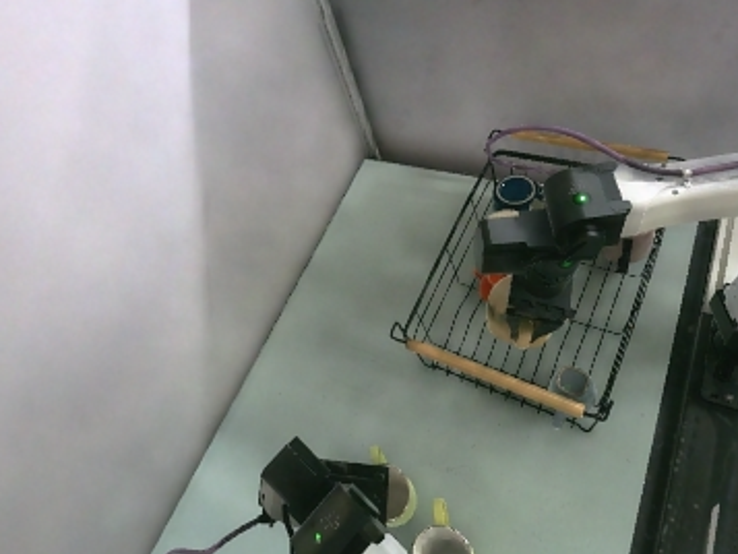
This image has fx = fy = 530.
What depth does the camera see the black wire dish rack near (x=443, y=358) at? Around 80.0 cm.
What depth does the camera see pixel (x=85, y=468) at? Around 78.0 cm.
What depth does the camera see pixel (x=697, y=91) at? Around 87.6 cm.
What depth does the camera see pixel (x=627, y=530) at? Around 82.4 cm.
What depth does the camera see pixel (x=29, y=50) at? Around 55.1 cm.
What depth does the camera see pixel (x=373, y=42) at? Around 103.0 cm.
